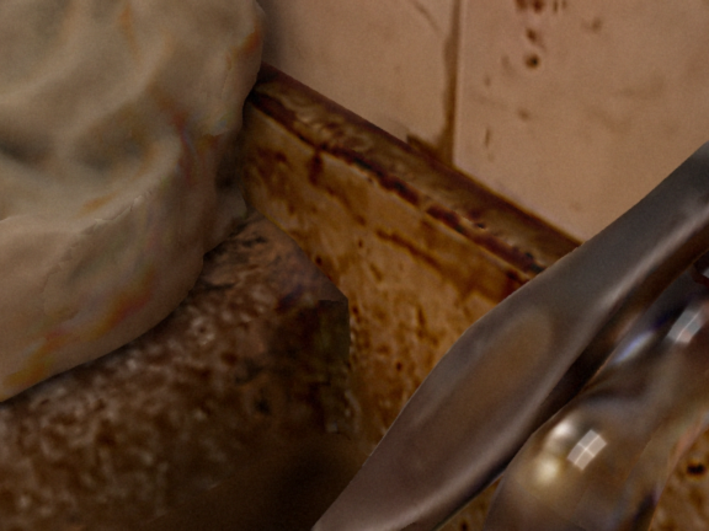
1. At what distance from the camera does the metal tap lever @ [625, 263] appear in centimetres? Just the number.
17.6
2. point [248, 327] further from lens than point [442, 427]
Yes.
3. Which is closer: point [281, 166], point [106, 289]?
point [106, 289]
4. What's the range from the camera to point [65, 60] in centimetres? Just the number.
35.8
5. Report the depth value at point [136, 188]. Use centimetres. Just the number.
35.4
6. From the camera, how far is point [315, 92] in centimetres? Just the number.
41.2
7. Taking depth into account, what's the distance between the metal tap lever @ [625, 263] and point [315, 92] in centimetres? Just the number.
24.8
